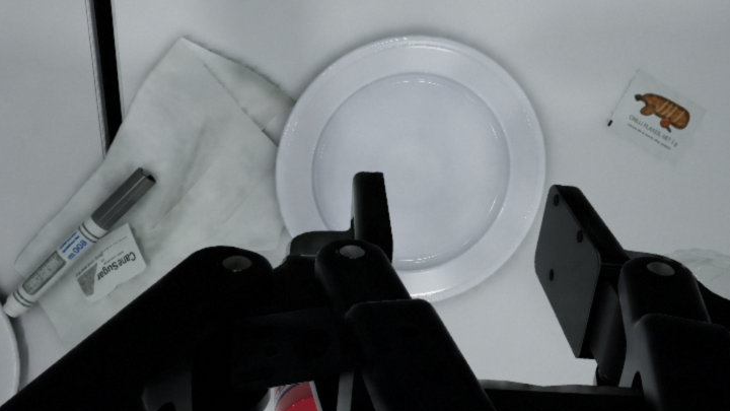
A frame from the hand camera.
The pen near (51,269) sits 492 mm from the camera.
By my estimate, the sweetener packet near (107,268) is 504 mm from the camera.
The distance from the spot at pixel (263,349) to the small packet near (665,120) is 491 mm.
The photo places the spot at pixel (593,257) at a depth of 136 mm.
Looking at the small packet near (665,120) and the spot at pixel (208,352), the camera sits closer to the spot at pixel (208,352).
The distance from the pen near (51,269) to the sweetener packet near (107,268) is 36 mm.
